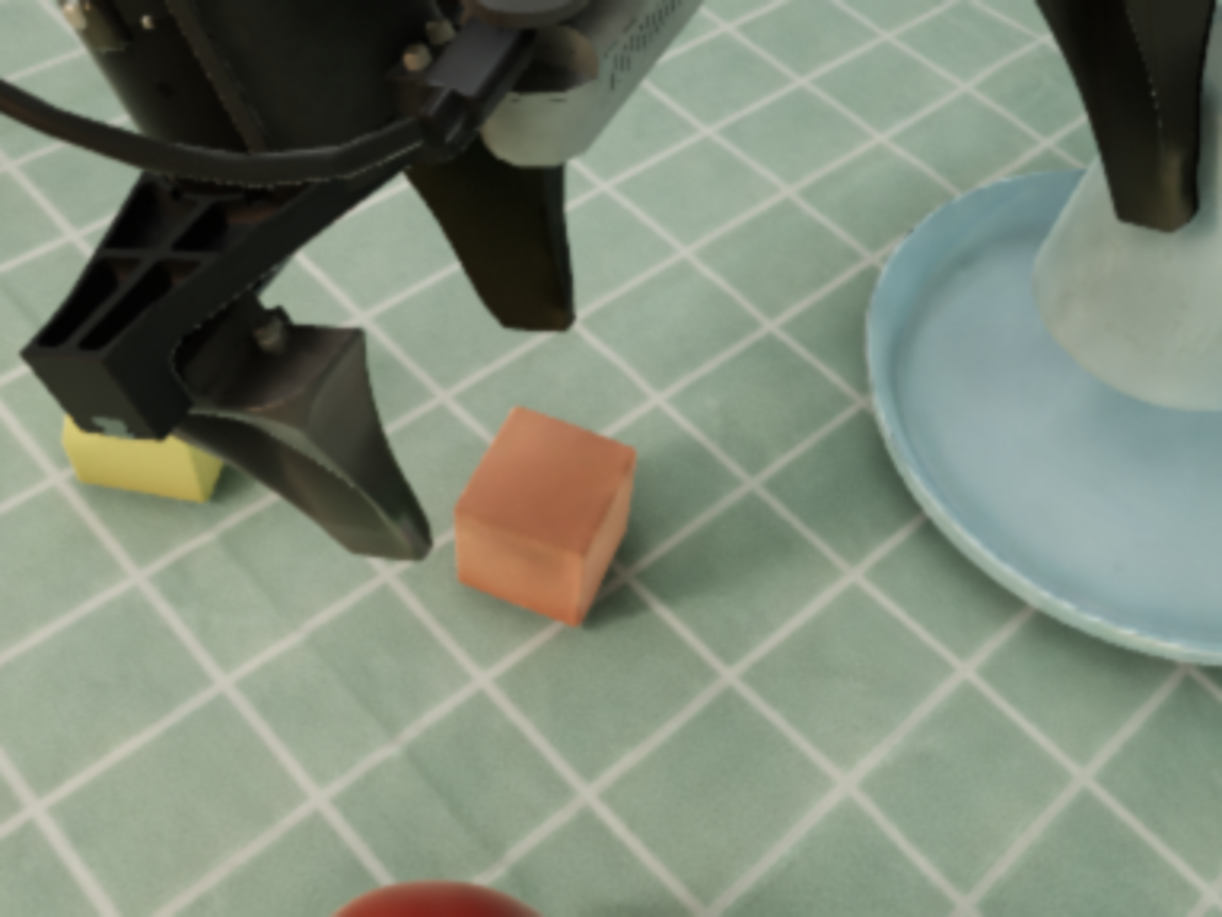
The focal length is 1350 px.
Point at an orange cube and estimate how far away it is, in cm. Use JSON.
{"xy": [564, 526], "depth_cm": 32.0}
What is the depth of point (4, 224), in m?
0.40
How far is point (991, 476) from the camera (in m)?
0.38
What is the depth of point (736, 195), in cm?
44.6
